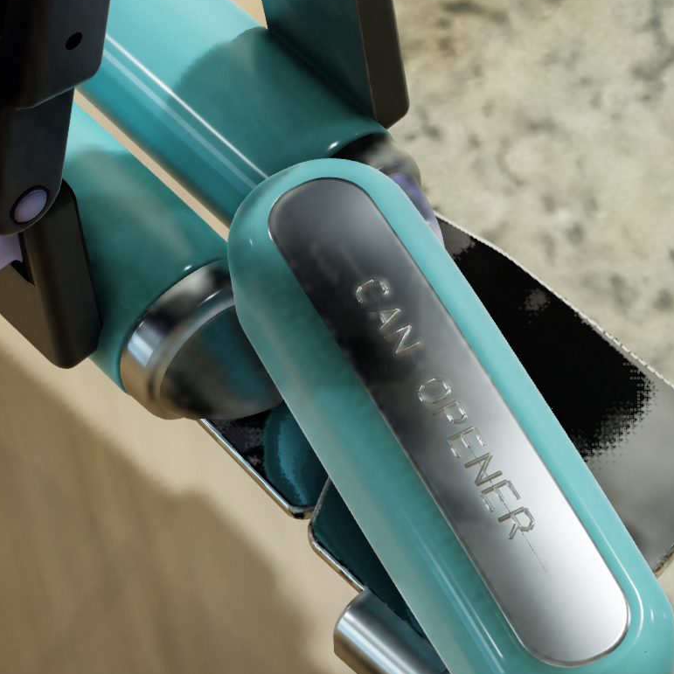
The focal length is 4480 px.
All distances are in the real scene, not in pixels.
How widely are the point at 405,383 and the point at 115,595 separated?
116 mm

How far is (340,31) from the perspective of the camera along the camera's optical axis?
1.881 ft

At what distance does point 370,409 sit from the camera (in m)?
0.530

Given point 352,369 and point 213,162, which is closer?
point 352,369

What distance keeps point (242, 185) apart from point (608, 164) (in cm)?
13.5

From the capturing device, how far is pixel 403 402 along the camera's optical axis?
53.0 cm

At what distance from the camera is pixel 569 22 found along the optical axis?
28.31 inches

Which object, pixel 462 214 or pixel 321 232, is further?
pixel 462 214

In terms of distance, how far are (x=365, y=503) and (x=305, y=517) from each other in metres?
0.035

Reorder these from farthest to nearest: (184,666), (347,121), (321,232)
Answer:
(184,666) → (347,121) → (321,232)

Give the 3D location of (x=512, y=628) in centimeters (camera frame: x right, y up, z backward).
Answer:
(2.0, -3.3, -51.3)

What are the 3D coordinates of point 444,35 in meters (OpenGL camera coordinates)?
(0.017, 0.048, -0.720)

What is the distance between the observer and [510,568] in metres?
0.517

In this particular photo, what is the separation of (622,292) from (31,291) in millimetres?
153

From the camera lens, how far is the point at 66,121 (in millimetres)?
531

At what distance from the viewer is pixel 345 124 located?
1.907 feet

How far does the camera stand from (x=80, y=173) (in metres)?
0.580
